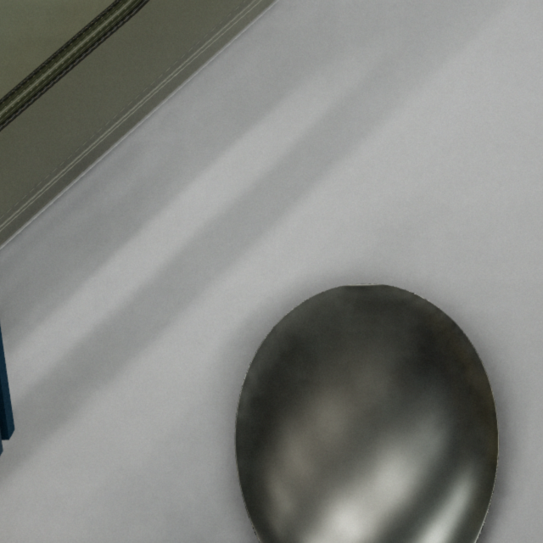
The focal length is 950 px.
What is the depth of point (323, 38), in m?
0.17
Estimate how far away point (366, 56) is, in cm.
16.4
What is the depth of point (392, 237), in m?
0.15
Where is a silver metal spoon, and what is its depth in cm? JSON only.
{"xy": [326, 448], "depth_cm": 14.1}
